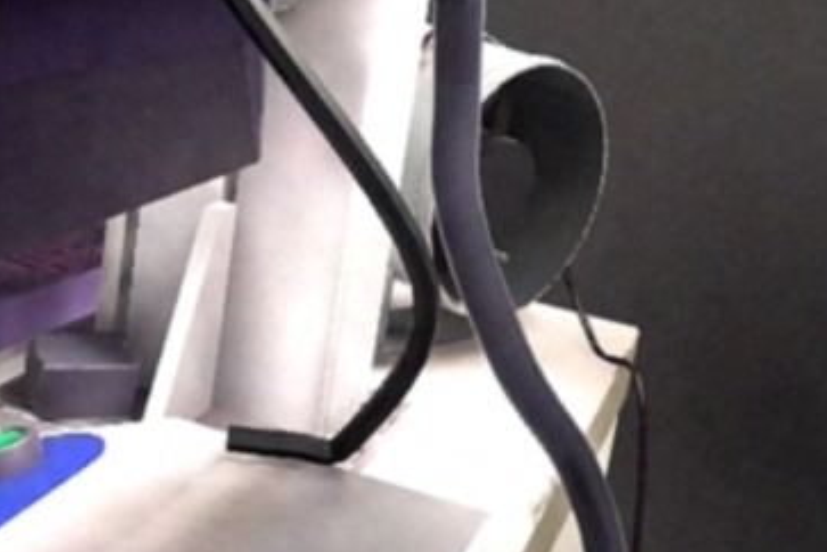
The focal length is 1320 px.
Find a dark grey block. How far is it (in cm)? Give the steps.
Position in the image: (103, 382)
Edge pixels: (25, 375), (138, 375)
Size in pixels = 138 − 25 = 113 px
True size ≈ 5.4 cm
Depth = focal length × true size ÷ size in pixels = 1320 × 5.4 ÷ 113 = 63.1 cm
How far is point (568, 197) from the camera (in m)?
0.802
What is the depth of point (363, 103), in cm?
57.4
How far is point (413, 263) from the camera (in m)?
0.393
